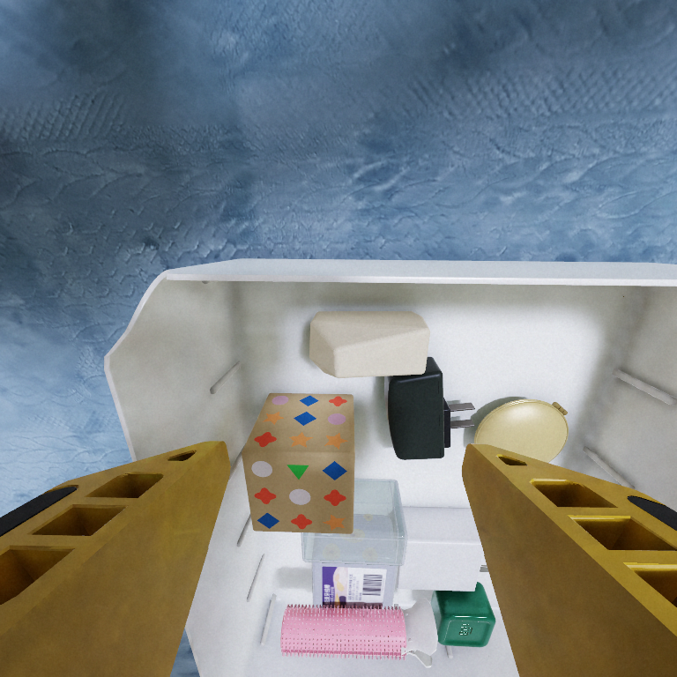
Is the beige block at <329, 348> nearer to the point the photo was taken from than the spot at <434, 405>? Answer yes or no. -> Yes.
How far back from the lens is the black power adapter at <420, 427>? -> 176 millimeters.
Which is the far one, the spot at <260, 516> or the pink roller at <353, 629>? -> The pink roller at <353, 629>.
In this image, which is closer: the spot at <197, 328> or the spot at <488, 408>? -> The spot at <197, 328>.
For this image, determine the depth of the brown patterned cube at <305, 477>. -> 150 millimeters.
Compare the depth of the spot at <323, 503> and the spot at <499, 583>; which is closer to the camera? -> The spot at <499, 583>.
The spot at <656, 492> is how far from the camera? -> 160 millimeters.
